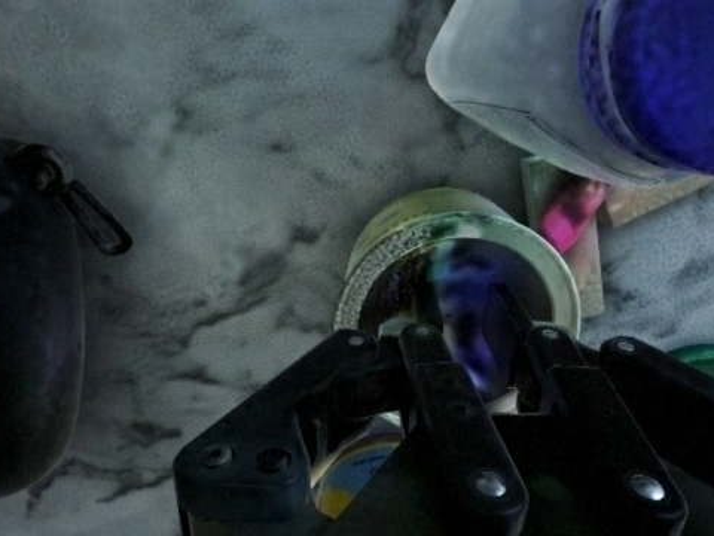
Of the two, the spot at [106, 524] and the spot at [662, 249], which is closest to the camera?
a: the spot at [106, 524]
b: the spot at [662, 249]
b
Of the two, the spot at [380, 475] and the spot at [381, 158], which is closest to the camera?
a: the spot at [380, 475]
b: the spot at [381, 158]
a
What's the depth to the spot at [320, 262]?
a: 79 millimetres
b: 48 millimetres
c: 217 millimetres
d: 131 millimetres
c
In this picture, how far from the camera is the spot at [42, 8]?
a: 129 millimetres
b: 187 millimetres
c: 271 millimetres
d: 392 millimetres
b
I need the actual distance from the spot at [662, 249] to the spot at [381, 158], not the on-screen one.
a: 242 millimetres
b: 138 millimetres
b
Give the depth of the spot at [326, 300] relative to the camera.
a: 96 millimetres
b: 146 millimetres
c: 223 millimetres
c
